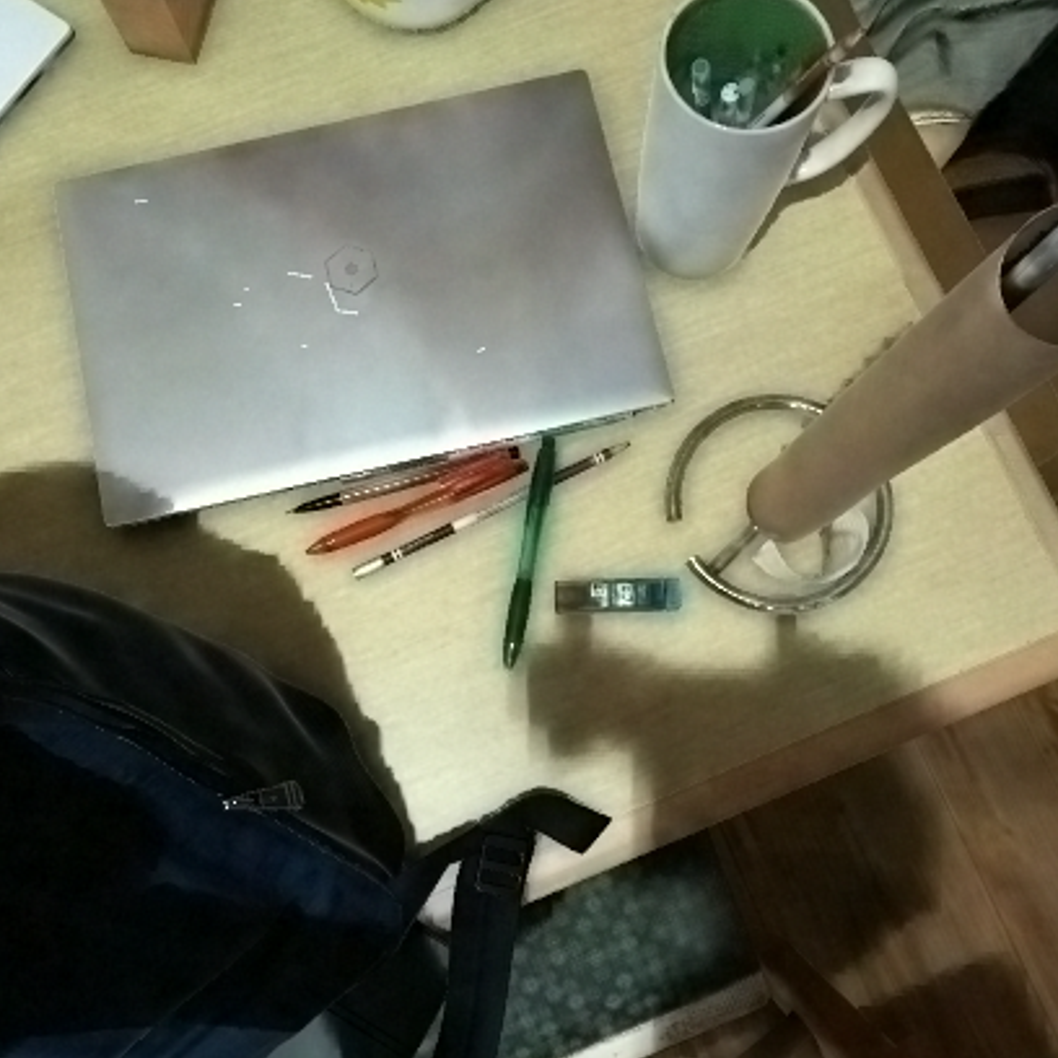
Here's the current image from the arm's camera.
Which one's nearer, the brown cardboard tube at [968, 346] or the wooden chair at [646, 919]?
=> brown cardboard tube
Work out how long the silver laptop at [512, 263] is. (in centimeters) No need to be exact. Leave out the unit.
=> 35
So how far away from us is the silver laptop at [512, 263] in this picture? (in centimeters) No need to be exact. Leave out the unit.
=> 55
